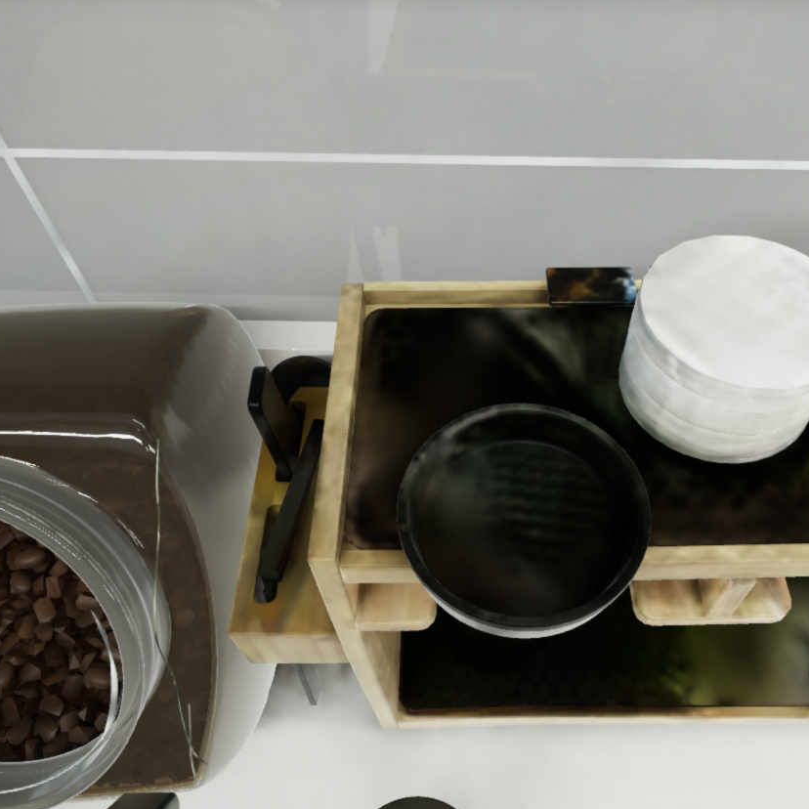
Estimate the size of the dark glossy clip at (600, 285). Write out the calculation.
Real size ≈ 3.2 cm
Edge pixels: (547, 287), (635, 285)
Size in the image = √((635 − 547)² + (287 − 285)²) = 88 px
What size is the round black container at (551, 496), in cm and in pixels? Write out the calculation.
Real size ≈ 6.9 cm
Edge pixels: (436, 431), (609, 604)
Size in the image = √((609 − 436)² + (604 − 431)²) = 245 px
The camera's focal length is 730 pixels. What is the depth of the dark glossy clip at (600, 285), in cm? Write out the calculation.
Distance from the camera = focal length × real size / size in the image = 730 × 3.2 / 88 = 26.5 cm
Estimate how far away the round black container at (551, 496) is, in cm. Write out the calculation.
Distance from the camera = focal length × real size / size in the image = 730 × 6.9 / 245 = 20.6 cm
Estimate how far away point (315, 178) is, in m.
0.316
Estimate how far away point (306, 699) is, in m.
0.378
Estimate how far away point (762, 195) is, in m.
0.318
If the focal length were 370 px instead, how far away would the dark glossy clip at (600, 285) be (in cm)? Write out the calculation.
Distance from the camera = focal length × real size / size in the image = 370 × 3.2 / 88 = 13.5 cm
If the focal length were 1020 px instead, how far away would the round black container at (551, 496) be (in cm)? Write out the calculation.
Distance from the camera = focal length × real size / size in the image = 1020 × 6.9 / 245 = 28.7 cm
